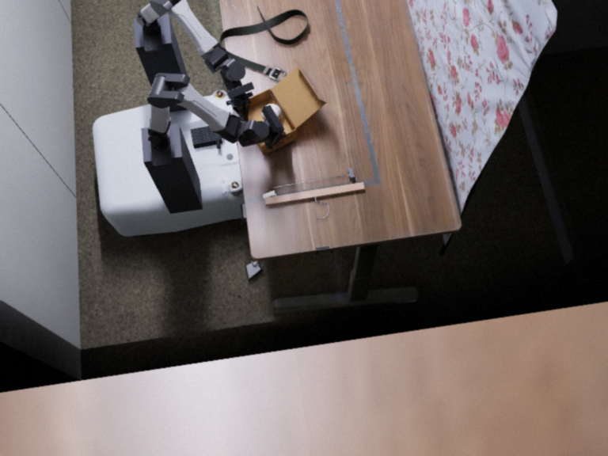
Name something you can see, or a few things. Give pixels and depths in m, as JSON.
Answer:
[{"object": "wooden hanger", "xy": [317, 193], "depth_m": 2.394}, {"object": "black belt", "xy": [293, 13], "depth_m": 2.671}]

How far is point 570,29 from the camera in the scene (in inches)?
135.41

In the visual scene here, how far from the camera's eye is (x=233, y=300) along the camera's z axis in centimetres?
315.8

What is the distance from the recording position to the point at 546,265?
3.19m

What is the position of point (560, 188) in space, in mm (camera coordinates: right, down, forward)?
(1254, -191, 3336)

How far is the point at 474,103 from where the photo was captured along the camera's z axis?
7.046 ft

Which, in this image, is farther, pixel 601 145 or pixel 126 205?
pixel 601 145

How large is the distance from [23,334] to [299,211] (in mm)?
1088

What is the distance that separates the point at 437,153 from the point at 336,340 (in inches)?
41.34

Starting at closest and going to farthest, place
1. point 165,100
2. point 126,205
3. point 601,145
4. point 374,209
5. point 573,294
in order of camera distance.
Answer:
point 165,100 < point 374,209 < point 126,205 < point 573,294 < point 601,145

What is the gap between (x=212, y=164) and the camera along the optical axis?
3.04 meters

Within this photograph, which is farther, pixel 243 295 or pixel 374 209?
pixel 243 295

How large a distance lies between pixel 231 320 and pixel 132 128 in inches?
38.39

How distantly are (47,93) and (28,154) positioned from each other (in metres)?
0.49

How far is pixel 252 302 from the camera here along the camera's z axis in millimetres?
3154

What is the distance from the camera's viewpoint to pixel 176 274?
3.21m

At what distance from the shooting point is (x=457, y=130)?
2353 mm

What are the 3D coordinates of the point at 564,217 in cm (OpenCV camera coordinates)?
(125.3, -5.1, 328.1)
